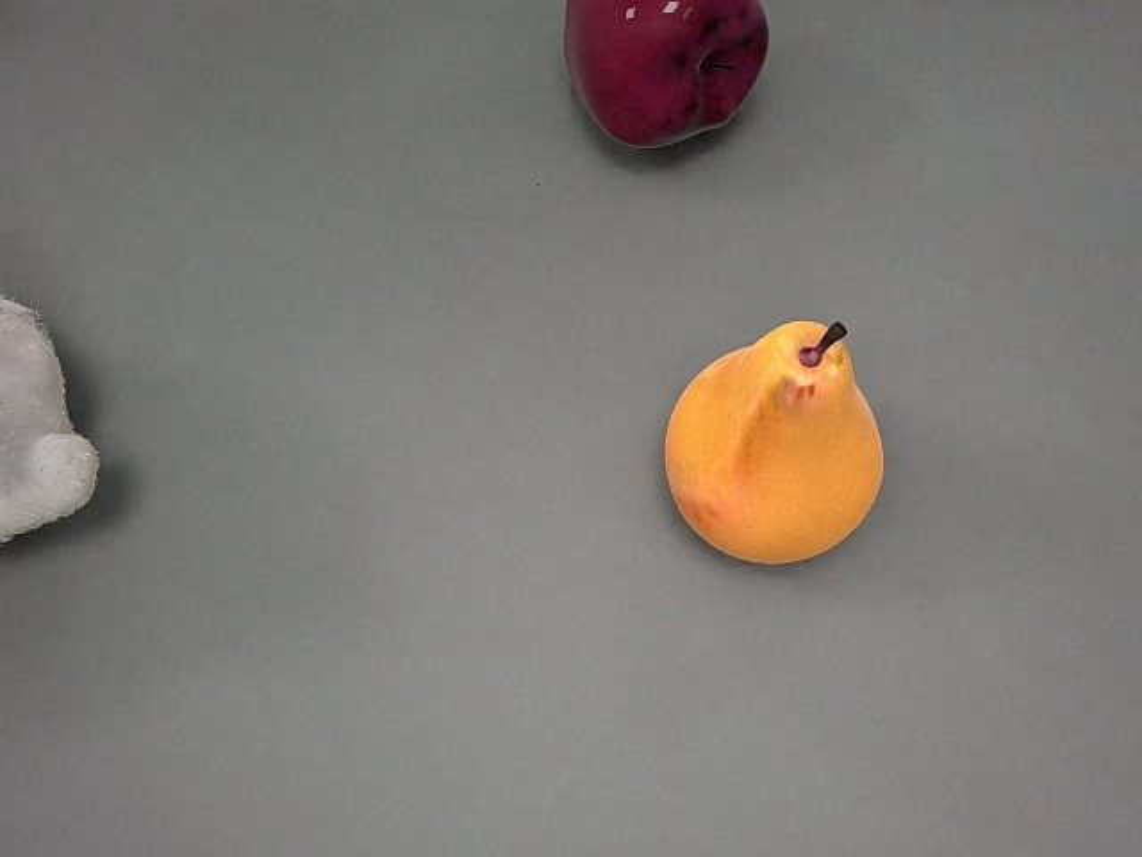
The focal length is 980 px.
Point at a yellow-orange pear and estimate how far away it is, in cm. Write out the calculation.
Position in the image: (737, 434)
Edges: (740, 350), (805, 558)
Span in pixels = √((805 - 740)² + (558 - 350)²) = 218 px
Physical span ≈ 7.1 cm
Distance from the camera = focal length · physical span / span in pixels = 980 · 7.1 / 218 = 31.9 cm
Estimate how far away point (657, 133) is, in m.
0.379
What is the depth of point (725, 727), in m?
0.328
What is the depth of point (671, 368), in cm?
38.0
